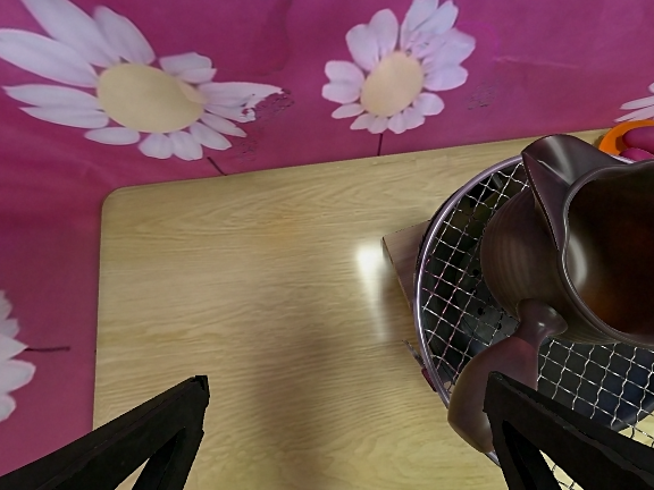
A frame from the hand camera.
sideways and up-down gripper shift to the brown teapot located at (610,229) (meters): 0.193 right, 0.023 up
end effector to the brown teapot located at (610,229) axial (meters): 0.118
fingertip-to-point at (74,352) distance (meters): 0.438
